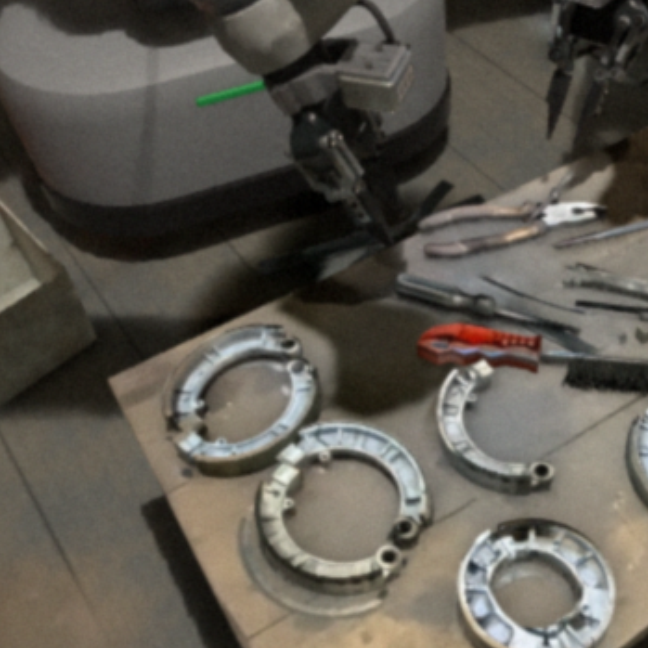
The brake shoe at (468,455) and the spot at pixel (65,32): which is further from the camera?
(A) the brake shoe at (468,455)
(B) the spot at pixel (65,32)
B
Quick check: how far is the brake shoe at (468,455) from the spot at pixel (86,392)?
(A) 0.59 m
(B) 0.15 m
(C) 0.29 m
A
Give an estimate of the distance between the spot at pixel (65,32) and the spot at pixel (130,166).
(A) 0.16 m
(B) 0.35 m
A
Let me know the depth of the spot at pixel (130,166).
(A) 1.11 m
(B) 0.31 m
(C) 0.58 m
A
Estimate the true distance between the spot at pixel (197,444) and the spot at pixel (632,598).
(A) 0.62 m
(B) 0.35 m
B
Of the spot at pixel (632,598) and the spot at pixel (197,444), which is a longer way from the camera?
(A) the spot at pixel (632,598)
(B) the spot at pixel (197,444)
B
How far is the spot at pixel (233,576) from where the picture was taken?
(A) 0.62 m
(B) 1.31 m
A
